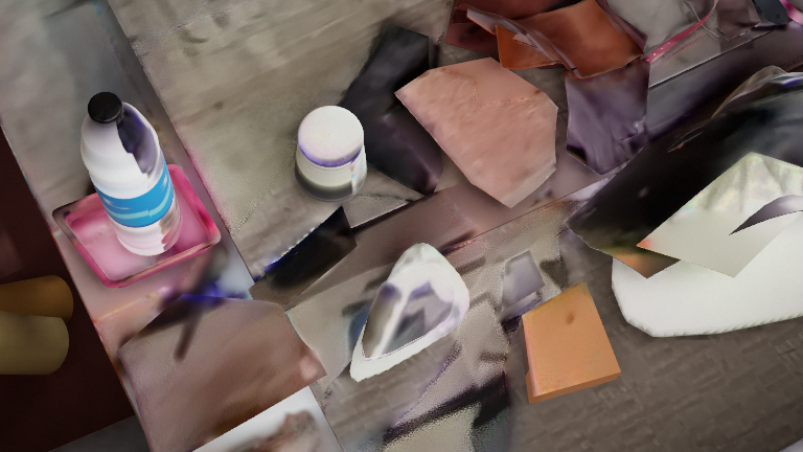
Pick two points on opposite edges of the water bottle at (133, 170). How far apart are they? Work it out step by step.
True size ≈ 7.4 cm
Edge pixels: (95, 188), (163, 158)
Apparent size = √((163 - 95)² + (188 - 158)²) = 74 px
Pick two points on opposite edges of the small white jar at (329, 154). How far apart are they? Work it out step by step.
True size ≈ 7.5 cm
Edge pixels: (296, 154), (364, 154)
Apparent size = 364 - 296 = 68 px
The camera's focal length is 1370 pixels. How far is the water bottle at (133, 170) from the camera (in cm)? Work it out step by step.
Depth = focal length × true size / apparent size = 1370 × 7.4 / 74 = 137.0 cm
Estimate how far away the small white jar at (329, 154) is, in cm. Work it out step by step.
Depth = focal length × true size / apparent size = 1370 × 7.5 / 68 = 151.1 cm
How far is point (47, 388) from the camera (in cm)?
224.9
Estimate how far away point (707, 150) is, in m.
1.522
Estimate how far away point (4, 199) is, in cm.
236.9
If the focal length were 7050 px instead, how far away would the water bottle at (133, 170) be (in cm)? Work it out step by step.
Depth = focal length × true size / apparent size = 7050 × 7.4 / 74 = 705.0 cm
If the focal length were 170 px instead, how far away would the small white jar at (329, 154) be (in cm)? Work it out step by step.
Depth = focal length × true size / apparent size = 170 × 7.5 / 68 = 18.8 cm
